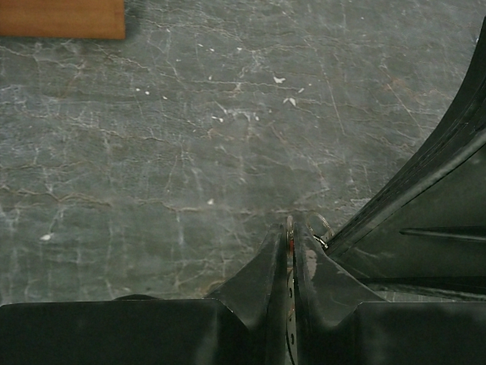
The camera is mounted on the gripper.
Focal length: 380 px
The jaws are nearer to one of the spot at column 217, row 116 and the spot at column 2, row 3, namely the spot at column 217, row 116.
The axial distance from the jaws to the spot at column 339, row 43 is 292 millimetres.
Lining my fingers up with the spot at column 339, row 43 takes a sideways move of 60 millimetres right.
